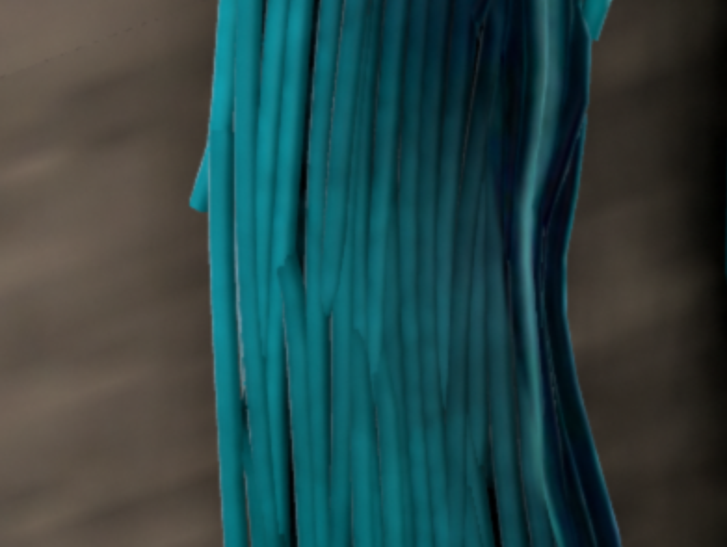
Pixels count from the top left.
Is the camera more than 6 cm away from the point at (467, 75)? Answer yes or no.

Yes.

does the point at (519, 172) exceed 5 cm in distance from the camera
Answer yes or no.

Yes.

How big is the depth gap between the point at (86, 285) and the point at (233, 172)?

3.7 cm behind.

What's the camera's distance to the point at (281, 384)?

10.9 cm.

distance camera the point at (231, 294)

It's about 10.9 cm away.

Need depth of the point at (333, 138) from the camera.

Its depth is about 10.5 cm.

Quick check: how far is the point at (281, 384) from the point at (86, 285)?

Approximately 4.8 cm.

